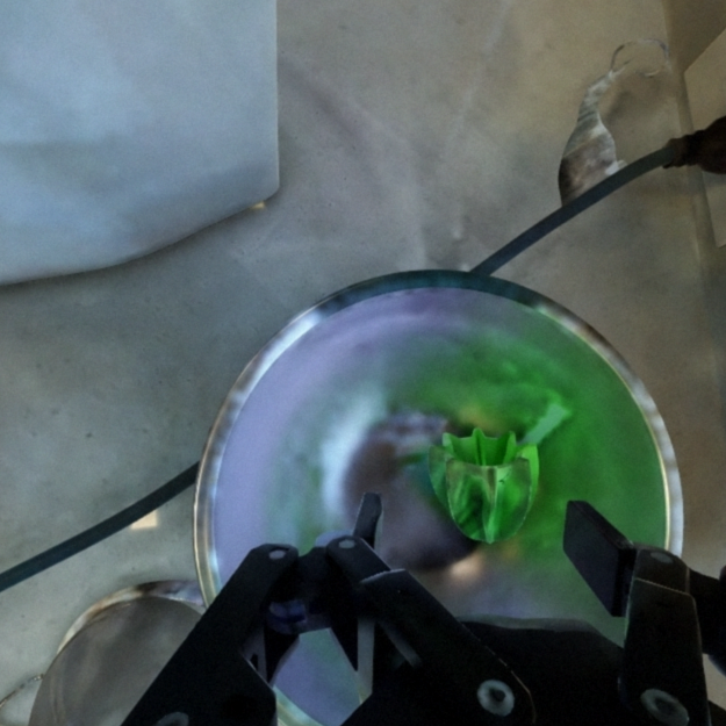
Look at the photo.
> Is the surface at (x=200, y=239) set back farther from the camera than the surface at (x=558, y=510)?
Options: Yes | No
Yes
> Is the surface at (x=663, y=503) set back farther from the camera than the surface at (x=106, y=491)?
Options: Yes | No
No
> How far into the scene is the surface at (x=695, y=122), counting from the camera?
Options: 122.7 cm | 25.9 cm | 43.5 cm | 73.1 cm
25.9 cm
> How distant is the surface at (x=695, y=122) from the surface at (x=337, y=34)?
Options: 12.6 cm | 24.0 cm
24.0 cm
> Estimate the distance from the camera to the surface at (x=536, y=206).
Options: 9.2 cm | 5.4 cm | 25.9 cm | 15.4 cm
25.9 cm
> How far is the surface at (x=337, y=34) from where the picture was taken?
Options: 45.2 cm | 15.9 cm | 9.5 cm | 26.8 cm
26.8 cm
